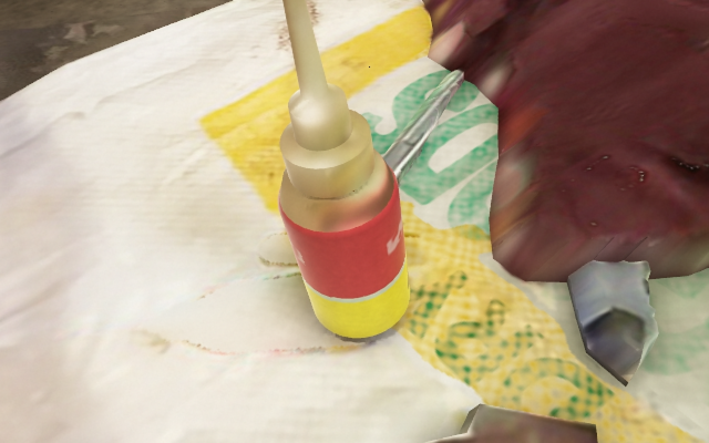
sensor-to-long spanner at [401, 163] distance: 266 mm
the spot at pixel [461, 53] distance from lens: 314 mm
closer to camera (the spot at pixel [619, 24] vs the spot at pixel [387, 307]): The spot at pixel [387, 307]
